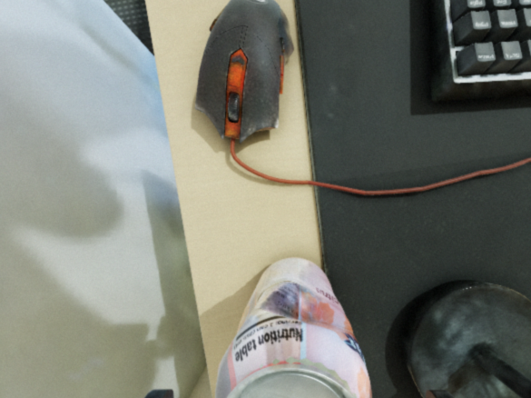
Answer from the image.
Looking at the image, how far left or right of the fingertips is the black desk lamp at (458, 327) in inches? Round it.
right by 5
Are the gripper fingertips closer than 20 inches to the black computer mouse at (262, 46)?
yes
In the gripper's own coordinates, how far up or down is the red mouse cable at (487, 171) from its approach axis in inches? Round it.
up by 4
I need to point straight at the spot at (505, 177). How much left/right, how much up/down in inches? Round it.
right by 8, up by 4
to reach the spot at (371, 210) the gripper should move how much each direction in its frame
Measure in inches. Round it.
right by 3, up by 2, forward by 4
